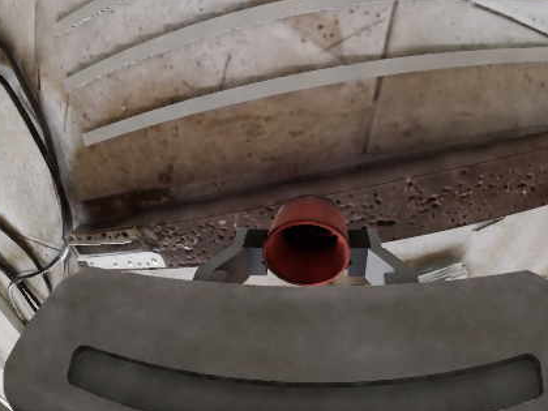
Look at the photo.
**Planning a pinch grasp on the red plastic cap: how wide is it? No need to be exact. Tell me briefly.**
Just about 4 centimeters.

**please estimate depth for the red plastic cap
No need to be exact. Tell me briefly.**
16 centimeters from the camera.

